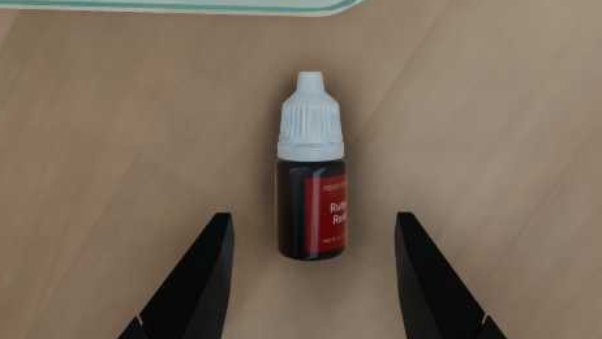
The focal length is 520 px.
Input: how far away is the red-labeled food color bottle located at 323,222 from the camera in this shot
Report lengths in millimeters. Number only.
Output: 130
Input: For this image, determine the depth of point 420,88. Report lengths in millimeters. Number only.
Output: 140
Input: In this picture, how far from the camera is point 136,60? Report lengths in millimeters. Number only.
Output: 144
